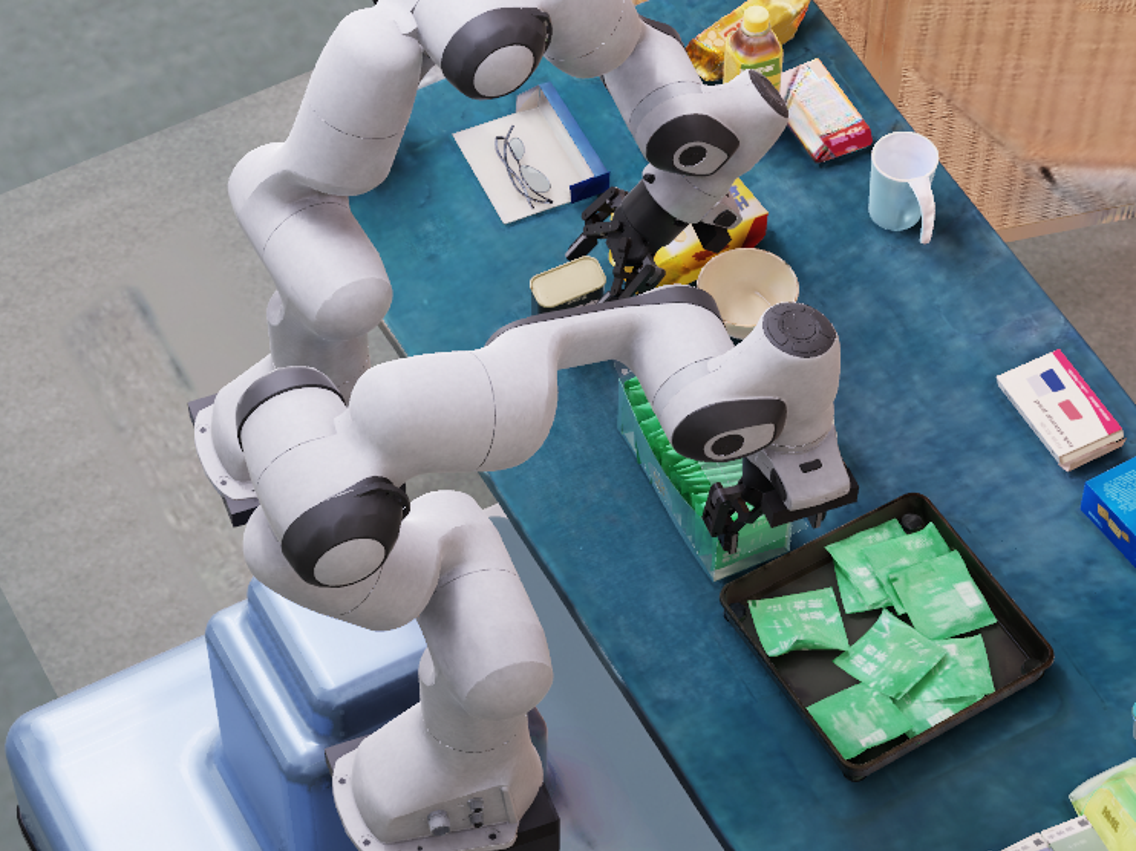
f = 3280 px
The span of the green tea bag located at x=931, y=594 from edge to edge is 8 centimeters.
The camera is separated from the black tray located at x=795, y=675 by 359 centimeters.
